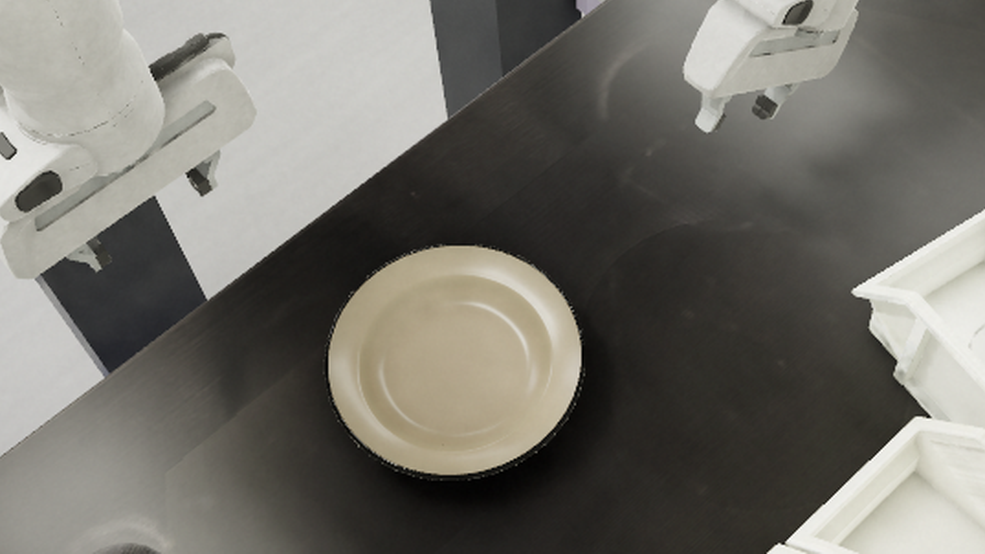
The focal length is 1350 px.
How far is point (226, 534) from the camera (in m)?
1.170
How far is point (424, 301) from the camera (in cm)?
123.5
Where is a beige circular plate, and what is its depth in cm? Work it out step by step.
Position in the image: (474, 380)
Endpoints: (325, 362), (585, 362)
Apparent span = 585 - 325 = 260 px
Physical span ≈ 22.8 cm
Depth = focal length * physical span / apparent span = 1350 * 22.8 / 260 = 118.4 cm
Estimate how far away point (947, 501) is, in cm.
112.5
